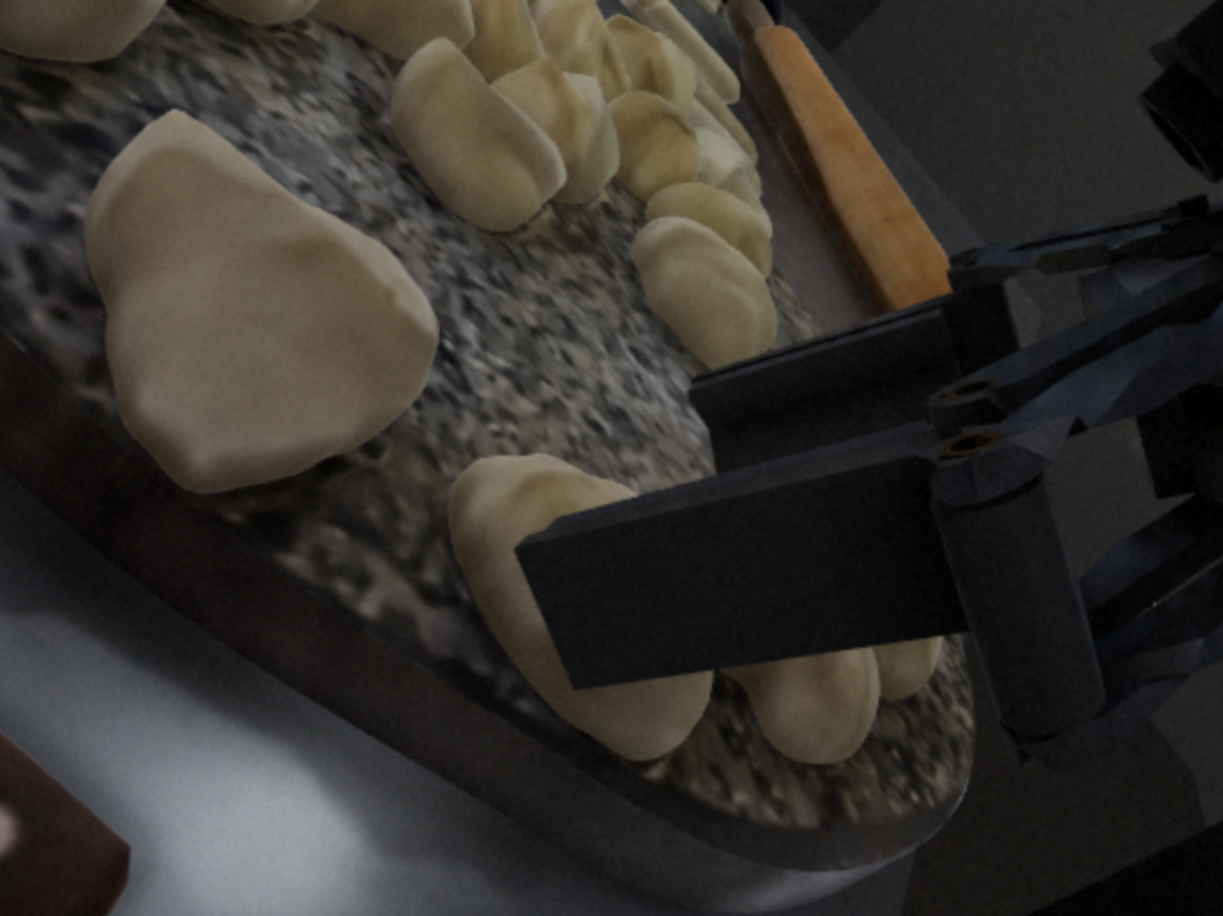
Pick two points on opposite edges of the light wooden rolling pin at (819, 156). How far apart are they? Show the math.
Actual size ≈ 6.2 cm
Endpoints: (795, 170), (864, 131)
Size in pixels = √((864 − 795)² + (170 − 131)²) = 79 px
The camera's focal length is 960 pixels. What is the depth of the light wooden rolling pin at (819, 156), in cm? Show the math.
Depth = focal length × actual size ÷ size in pixels = 960 × 6.2 ÷ 79 = 75.3 cm
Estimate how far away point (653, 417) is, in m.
0.271
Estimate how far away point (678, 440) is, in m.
0.273
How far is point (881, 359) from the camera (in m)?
0.195
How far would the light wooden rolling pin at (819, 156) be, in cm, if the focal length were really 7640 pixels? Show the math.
Depth = focal length × actual size ÷ size in pixels = 7640 × 6.2 ÷ 79 = 599.6 cm
